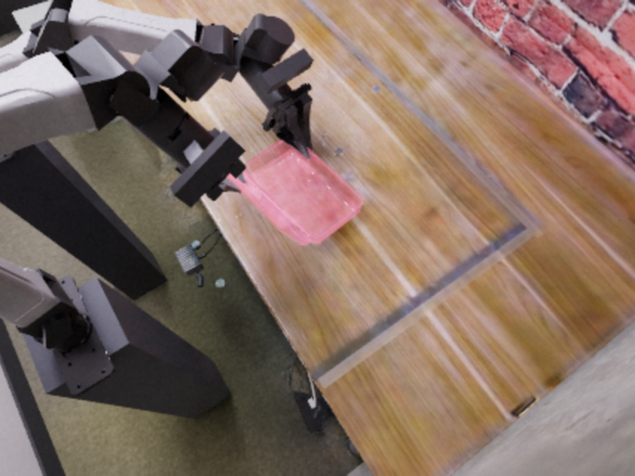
The pink pencil case located at (293, 191) has a depth from the camera of 0.825 metres.
The pink pencil case located at (293, 191) and point (497, 274) sit about 0.398 metres from each other.
In camera coordinates, point (451, 31) has a depth of 1.012 metres.
From the viewpoint, point (348, 454) is farther than point (497, 274) by approximately 0.664 metres.
Measured from the camera, the closer of point (574, 287) and point (8, 237) is point (574, 287).
